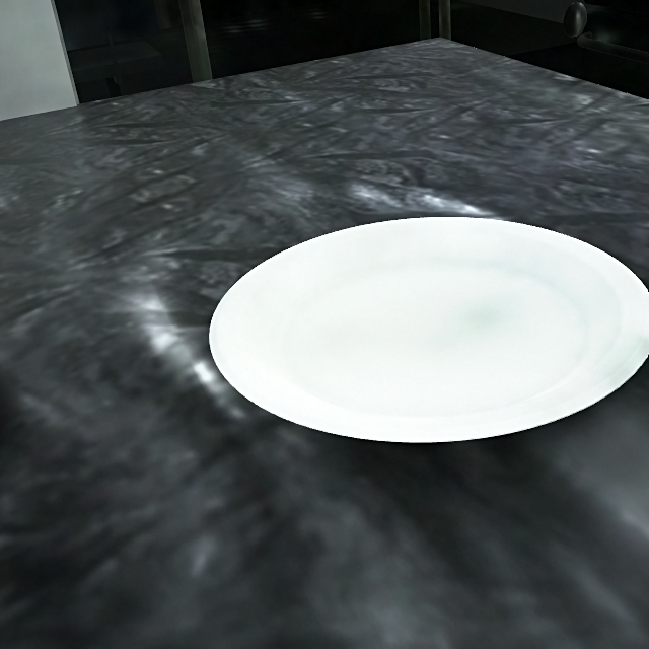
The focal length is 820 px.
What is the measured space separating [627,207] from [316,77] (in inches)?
19.97

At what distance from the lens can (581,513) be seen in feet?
1.037

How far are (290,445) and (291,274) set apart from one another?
148mm

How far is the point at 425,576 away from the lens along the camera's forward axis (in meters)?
0.297

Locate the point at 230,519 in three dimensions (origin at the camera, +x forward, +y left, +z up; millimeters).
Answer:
(332, 38, -79)

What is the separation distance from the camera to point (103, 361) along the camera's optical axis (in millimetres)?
450

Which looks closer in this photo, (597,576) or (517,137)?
(597,576)

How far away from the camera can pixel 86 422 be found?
401 mm

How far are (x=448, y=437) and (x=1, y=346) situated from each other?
0.916 ft

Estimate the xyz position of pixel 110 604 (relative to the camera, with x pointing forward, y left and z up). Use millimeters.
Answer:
(300, 79, -103)

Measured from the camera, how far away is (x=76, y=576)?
1.028 ft

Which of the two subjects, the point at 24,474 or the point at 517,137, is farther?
the point at 517,137

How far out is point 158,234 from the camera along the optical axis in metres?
0.598

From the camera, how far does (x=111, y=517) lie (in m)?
0.340

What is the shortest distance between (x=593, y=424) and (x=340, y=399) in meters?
0.117

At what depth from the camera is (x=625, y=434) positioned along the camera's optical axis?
0.354m

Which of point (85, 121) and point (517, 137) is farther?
point (85, 121)

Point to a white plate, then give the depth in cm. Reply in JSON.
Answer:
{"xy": [411, 370], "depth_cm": 41.0}
